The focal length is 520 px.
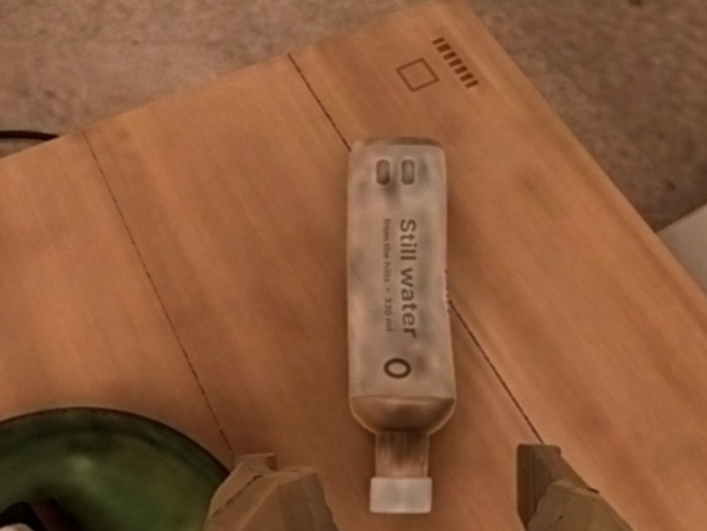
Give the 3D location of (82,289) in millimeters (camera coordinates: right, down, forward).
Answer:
(-165, 15, 324)

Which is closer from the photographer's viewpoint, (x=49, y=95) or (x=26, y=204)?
(x=26, y=204)

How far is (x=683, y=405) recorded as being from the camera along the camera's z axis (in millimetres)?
304

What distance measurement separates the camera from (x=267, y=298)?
12.77 inches

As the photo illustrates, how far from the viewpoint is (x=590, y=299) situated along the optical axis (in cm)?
32.8

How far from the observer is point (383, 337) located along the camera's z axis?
26.3 centimetres

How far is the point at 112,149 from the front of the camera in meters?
0.363

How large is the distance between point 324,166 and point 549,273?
0.166 metres

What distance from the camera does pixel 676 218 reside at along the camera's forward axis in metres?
0.867

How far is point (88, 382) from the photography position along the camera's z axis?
303 millimetres

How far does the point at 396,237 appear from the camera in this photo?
0.284 metres

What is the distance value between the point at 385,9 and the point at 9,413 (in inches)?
38.10

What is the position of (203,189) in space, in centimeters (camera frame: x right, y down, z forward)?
(-10.0, -5.1, 35.3)

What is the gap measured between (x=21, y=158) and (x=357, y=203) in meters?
0.235

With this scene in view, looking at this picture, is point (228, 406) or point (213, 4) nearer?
point (228, 406)

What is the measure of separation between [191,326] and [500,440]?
19.4 centimetres

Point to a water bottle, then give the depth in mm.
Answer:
(404, 278), 275 mm

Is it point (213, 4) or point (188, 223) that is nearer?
point (188, 223)
